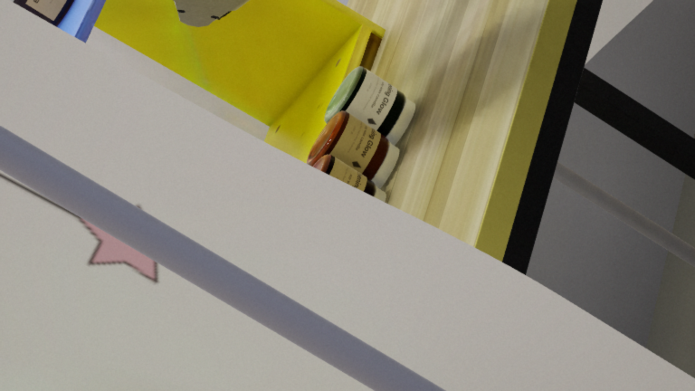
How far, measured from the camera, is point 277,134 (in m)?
2.483

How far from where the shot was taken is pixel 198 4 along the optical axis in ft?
6.499

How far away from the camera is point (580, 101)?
266.0 cm

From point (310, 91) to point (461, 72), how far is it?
17.43 inches

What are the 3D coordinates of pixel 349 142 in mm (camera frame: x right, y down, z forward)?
(2, -47, 2034)

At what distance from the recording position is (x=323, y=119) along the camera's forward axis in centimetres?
231.9

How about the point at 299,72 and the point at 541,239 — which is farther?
the point at 541,239

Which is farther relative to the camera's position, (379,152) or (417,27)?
(417,27)

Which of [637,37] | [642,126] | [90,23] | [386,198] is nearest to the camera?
[386,198]

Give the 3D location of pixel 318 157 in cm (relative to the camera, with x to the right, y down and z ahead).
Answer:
(-2.6, -3.4, 203.7)

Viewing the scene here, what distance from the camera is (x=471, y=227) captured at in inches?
68.33

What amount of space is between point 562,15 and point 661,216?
1.644m

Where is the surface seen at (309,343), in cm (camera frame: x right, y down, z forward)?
(-2.3, 8.7, 133.6)

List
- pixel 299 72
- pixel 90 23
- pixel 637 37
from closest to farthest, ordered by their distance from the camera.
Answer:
pixel 90 23 < pixel 299 72 < pixel 637 37

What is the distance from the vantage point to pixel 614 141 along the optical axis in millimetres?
3533

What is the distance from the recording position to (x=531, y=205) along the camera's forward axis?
1.859m

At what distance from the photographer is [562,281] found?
10.919ft

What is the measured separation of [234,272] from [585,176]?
218.2 cm

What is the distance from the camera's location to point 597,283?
3363 millimetres

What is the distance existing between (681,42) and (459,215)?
2.022m

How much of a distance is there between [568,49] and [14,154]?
794 mm

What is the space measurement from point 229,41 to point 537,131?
726 millimetres

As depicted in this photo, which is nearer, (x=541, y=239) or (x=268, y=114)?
(x=268, y=114)
